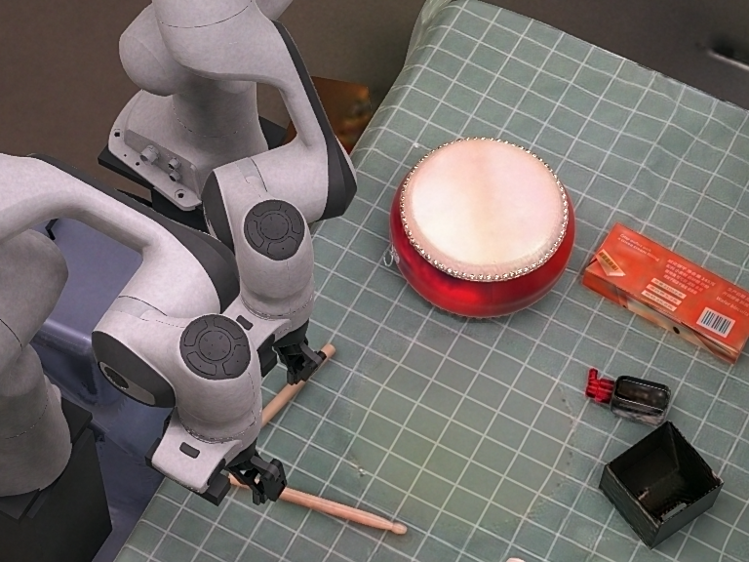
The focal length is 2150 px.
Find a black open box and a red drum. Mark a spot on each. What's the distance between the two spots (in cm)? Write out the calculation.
Black open box: pixel (639, 487), depth ≈ 274.6 cm
Red drum: pixel (460, 213), depth ≈ 278.6 cm
Offset in the image plane ≈ 41.8 cm
Depth offset = 278.6 - 274.6 = 4.0 cm
Straight-line distance = √(offset in the image plane² + depth offset²) = √(41.8² + 4.0²) = 42.0 cm
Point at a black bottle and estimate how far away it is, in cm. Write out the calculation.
Position in the image: (627, 394)
Edges: (612, 393), (667, 406)
Span in pixels = √((667 - 612)² + (406 - 393)²) = 57 px
True span ≈ 7.3 cm
Distance from the camera = focal length × true span / span in pixels = 2150 × 7.3 / 57 = 275.4 cm
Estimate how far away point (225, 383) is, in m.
2.111
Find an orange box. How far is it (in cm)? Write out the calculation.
Position in the image: (649, 270)
Edges: (656, 323), (689, 261)
Span in pixels = √((689 - 656)² + (323 - 261)²) = 70 px
True span ≈ 9.5 cm
Distance from the camera = focal length × true span / span in pixels = 2150 × 9.5 / 70 = 291.8 cm
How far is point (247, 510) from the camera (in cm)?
271.8
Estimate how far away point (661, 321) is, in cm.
285.1
